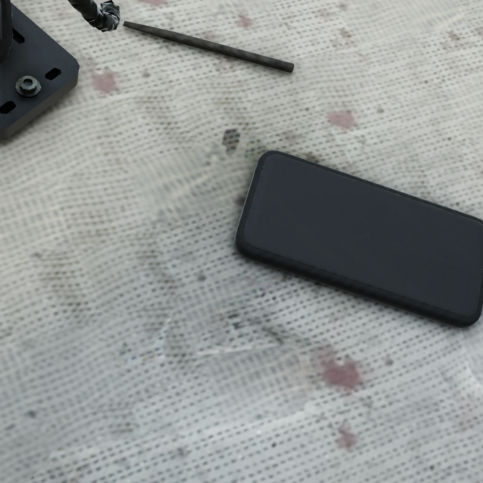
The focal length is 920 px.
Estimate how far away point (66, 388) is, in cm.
47.3
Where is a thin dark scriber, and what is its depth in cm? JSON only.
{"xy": [168, 34], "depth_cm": 57.8}
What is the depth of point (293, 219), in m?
0.531
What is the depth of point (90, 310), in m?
0.494
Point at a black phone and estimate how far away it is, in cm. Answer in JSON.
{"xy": [345, 237], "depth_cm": 53.3}
